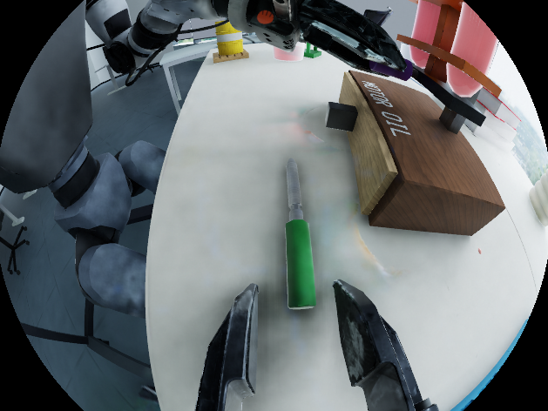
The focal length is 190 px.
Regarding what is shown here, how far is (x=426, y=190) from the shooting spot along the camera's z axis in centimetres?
7.8

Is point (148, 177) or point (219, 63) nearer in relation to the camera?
point (148, 177)

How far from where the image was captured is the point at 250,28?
10.1 centimetres

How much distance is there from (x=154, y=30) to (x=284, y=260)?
0.265 m

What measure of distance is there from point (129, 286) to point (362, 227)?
270 mm

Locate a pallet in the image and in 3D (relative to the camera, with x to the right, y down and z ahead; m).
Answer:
[216,58], at (-0.128, -0.328, 0.330)

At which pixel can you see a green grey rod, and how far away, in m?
(296, 250), 0.093 m

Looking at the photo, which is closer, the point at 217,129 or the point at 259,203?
the point at 259,203

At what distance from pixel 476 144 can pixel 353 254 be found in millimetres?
374

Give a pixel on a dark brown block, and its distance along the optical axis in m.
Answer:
[433, 174], 0.080 m

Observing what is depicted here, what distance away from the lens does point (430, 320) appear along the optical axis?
0.251 feet

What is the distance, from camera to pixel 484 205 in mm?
73

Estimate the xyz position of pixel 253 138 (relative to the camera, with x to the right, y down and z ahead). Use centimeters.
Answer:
(-1.8, -5.9, 16.4)

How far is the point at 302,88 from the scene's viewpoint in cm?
23.4

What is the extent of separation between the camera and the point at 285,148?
156 mm

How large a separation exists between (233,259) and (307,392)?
0.085m

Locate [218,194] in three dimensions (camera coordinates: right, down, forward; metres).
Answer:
(-0.039, -0.008, 0.130)

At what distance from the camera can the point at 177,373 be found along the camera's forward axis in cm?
6.5

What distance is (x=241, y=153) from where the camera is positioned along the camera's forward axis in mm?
153

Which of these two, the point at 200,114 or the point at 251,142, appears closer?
the point at 251,142
